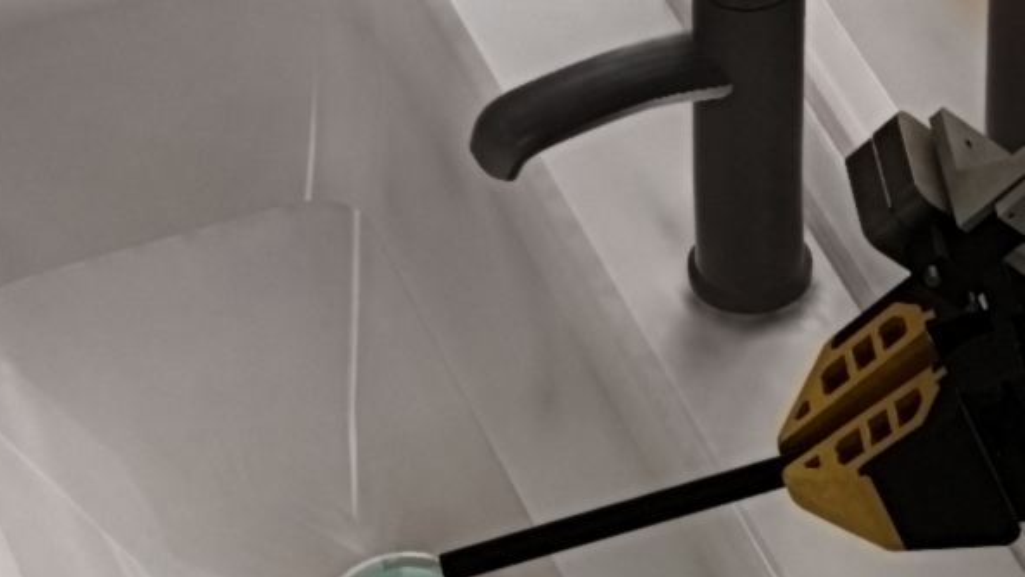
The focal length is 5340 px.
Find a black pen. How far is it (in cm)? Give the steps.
Location: (503, 545)
Endpoints: (442, 568), (782, 471)
Apparent size = √((782 − 442)² + (568 − 471)²) = 354 px
Physical size ≈ 10.9 cm
Distance from the camera = focal length × physical size ÷ apparent size = 5340 × 10.9 ÷ 354 = 164.4 cm
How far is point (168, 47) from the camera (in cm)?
211.3
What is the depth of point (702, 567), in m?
1.873
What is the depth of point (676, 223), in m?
1.960
